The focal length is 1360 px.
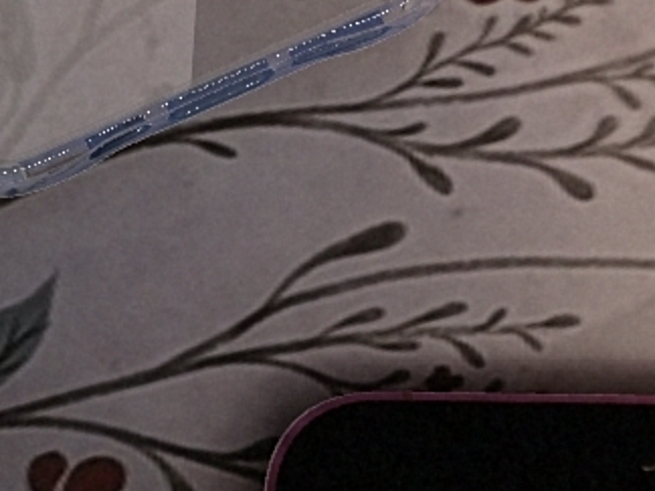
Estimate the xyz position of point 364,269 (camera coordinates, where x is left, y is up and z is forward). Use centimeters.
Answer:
(-0.5, -0.3, 16.9)

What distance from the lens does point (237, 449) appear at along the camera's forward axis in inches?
6.45

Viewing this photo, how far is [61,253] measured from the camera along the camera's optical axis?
0.542 ft

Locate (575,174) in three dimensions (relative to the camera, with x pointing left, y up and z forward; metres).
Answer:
(-0.031, 0.009, 0.173)

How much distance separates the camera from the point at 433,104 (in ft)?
0.567

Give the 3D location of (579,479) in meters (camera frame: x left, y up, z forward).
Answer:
(-0.029, -0.027, 0.156)

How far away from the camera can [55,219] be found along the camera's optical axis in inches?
6.53

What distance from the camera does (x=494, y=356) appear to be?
16.9 centimetres

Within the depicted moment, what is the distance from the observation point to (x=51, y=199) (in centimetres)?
16.6

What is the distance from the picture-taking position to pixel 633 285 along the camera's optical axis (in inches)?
6.77

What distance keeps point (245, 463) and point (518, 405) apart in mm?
34

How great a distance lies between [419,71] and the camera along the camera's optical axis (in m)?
0.173

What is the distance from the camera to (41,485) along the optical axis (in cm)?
16.1
